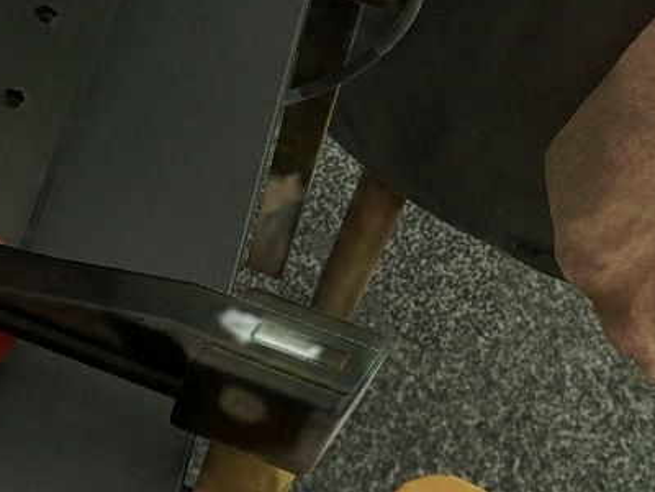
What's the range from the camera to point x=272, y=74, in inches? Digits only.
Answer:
12.9
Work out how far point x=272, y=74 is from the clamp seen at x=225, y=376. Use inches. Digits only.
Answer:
4.4
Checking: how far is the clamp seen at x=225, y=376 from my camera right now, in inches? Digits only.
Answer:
9.3
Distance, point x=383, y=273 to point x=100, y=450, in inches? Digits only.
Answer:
40.0
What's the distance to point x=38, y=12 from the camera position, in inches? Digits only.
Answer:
12.3
